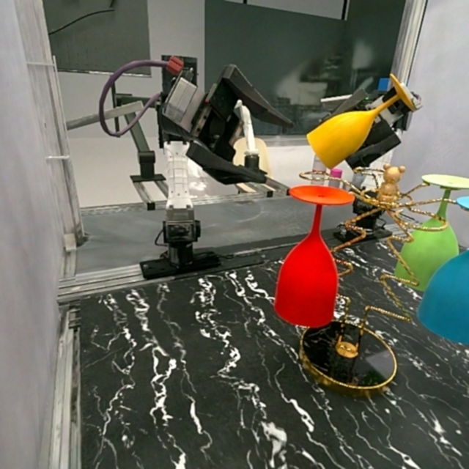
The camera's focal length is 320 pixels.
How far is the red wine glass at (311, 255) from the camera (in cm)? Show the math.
Actual size: about 18.1 cm
Edge pixels: (299, 326), (323, 186)
Size in the image = sqrt((323 - 299)^2 + (326 - 186)^2) = 142 px
Distance = focal length * actual size / size in the image = 320 * 18.1 / 142 = 40.8 cm
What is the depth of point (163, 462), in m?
0.389
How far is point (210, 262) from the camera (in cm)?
82.5
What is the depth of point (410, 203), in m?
0.411
